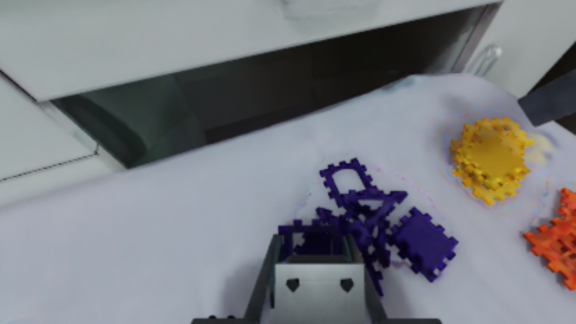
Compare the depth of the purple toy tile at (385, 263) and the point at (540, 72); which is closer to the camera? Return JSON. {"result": "purple toy tile at (385, 263)"}
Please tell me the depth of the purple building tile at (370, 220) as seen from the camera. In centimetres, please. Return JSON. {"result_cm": 20.0}
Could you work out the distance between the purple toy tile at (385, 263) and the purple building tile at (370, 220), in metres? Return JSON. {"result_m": 0.038}
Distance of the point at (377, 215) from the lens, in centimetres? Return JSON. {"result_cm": 20.3}
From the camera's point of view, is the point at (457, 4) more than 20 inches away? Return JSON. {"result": false}
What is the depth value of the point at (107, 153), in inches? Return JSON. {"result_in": 10.5}
